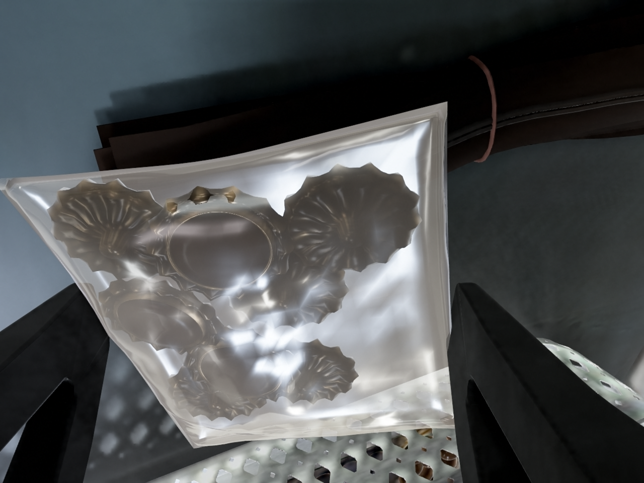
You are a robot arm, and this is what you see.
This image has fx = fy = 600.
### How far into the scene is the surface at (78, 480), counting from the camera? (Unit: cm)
Around 9.0 centimetres

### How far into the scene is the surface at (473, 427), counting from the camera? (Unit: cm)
Around 8.6 centimetres

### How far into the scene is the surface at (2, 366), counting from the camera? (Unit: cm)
Around 6.9 centimetres

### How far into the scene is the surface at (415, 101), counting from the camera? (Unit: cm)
Around 16.9 centimetres

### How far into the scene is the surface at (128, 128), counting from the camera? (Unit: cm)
Around 15.2 centimetres

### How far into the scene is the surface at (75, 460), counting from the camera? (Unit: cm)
Around 8.9 centimetres

